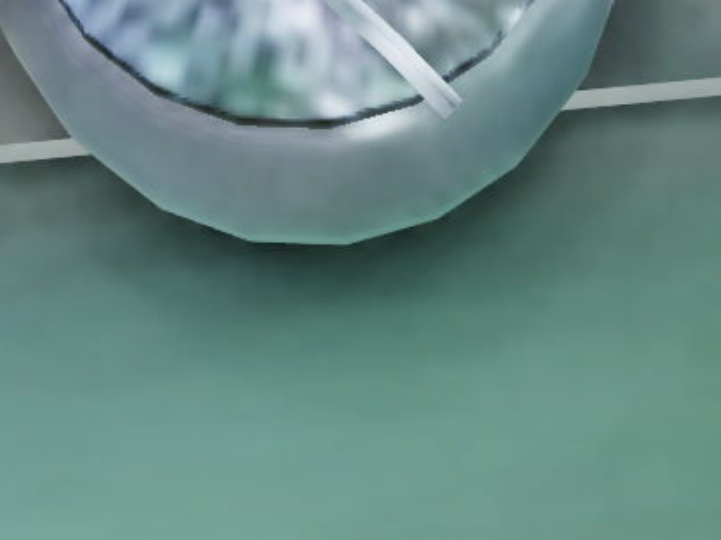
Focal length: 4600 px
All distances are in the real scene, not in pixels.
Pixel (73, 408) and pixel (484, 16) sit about 7.1 cm from each other.
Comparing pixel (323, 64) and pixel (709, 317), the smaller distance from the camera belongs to pixel (323, 64).
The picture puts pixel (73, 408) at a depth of 39.5 cm.
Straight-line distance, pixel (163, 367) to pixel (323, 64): 6.2 cm.
